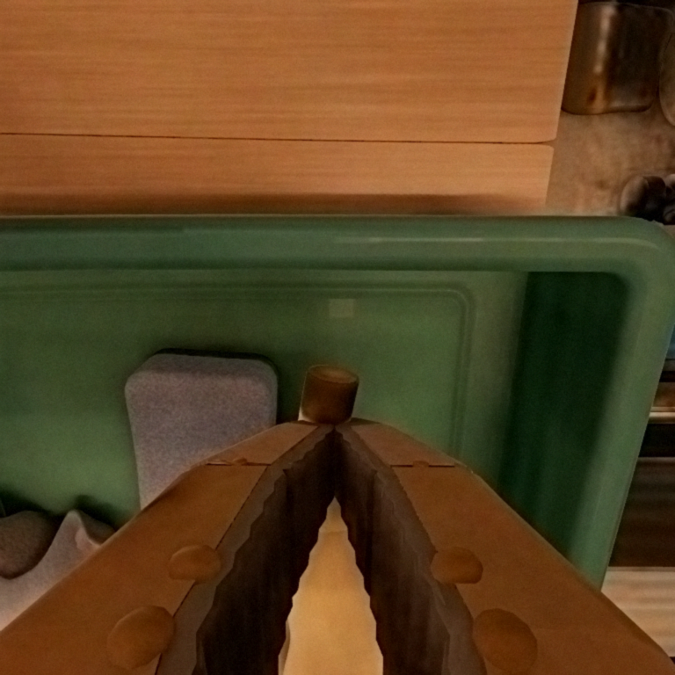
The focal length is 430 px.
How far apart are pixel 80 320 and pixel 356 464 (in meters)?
0.168

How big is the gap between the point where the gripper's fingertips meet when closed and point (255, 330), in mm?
88

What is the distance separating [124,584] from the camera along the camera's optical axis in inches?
2.11

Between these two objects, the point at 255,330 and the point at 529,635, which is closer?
the point at 529,635

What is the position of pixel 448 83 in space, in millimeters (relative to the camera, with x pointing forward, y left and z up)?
(174, -45, 103)

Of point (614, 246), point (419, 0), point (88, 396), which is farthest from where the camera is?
point (88, 396)

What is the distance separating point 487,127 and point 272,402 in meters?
0.149

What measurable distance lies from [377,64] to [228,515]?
175mm

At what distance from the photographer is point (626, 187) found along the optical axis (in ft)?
1.972

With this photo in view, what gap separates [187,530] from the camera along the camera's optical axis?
0.212ft

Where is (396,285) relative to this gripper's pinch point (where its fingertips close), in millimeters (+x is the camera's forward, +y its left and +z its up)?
(66, -29, 53)

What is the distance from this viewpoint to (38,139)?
0.181 meters

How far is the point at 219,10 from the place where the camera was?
0.543 ft

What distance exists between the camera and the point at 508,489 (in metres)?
0.220

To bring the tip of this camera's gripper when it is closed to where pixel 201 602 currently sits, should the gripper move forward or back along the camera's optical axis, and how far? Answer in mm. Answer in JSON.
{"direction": "back", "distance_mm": 80}

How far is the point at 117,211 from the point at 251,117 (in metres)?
0.073

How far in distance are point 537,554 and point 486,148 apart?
6.63 inches

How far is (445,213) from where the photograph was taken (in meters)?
0.191

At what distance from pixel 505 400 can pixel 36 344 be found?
23.1 centimetres

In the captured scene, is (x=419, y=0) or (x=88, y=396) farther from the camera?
(x=88, y=396)

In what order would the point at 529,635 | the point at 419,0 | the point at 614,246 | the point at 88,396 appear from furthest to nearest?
the point at 88,396 > the point at 419,0 > the point at 614,246 > the point at 529,635

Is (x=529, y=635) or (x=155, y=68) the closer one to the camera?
(x=529, y=635)

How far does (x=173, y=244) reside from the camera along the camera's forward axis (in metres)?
0.122

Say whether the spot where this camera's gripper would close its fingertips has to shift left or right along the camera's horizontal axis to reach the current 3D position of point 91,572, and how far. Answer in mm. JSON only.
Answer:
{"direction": "left", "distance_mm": 30}

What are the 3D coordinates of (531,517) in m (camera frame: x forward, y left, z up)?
(0.196, -0.088, -0.082)

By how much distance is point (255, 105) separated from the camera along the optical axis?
0.177 m

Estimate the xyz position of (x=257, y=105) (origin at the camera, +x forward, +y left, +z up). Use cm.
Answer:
(17.7, 3.3, 9.5)
